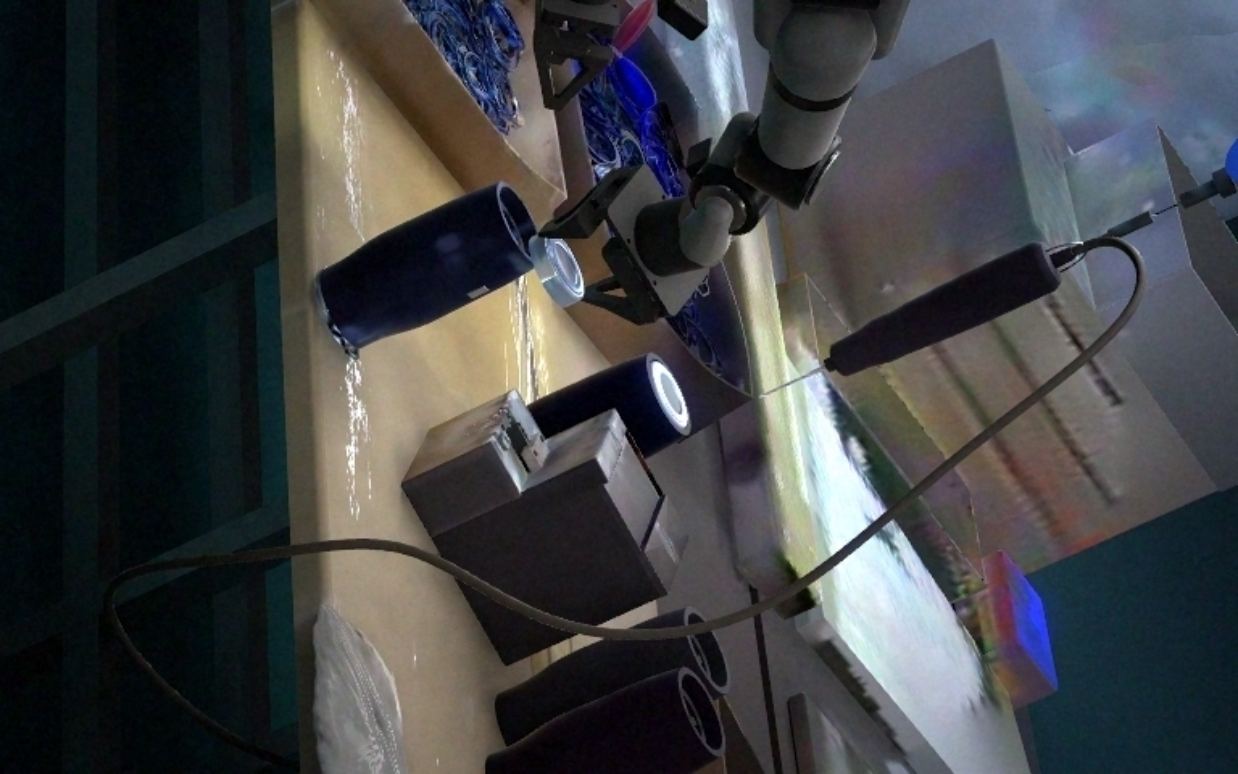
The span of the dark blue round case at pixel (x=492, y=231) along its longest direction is 0.18 meters.
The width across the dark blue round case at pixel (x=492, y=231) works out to 0.08 meters.
